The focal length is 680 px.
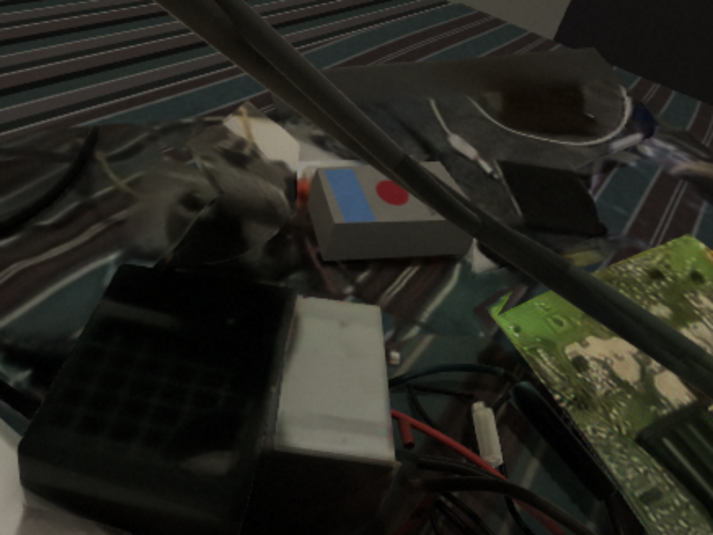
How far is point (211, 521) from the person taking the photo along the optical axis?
8.05 inches

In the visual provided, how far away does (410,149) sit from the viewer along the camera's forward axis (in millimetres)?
540

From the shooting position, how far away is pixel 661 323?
166 millimetres

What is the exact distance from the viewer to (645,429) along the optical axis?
0.328 m

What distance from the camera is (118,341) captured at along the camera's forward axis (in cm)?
24.4

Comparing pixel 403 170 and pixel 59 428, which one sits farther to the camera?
pixel 59 428

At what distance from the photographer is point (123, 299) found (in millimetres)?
261

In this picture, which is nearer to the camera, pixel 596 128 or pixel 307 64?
pixel 307 64

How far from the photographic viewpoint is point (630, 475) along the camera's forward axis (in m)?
0.311

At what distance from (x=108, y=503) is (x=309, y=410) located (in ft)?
0.266

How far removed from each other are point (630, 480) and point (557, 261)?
18.6cm

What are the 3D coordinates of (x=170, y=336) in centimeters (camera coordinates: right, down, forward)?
(-7.1, 2.6, 25.3)

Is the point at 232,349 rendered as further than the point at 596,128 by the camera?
No

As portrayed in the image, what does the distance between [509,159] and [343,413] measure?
34.3 centimetres

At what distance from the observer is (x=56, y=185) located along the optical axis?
383 millimetres

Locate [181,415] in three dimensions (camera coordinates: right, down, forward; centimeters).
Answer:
(-6.0, 5.0, 22.7)

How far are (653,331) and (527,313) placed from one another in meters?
0.194
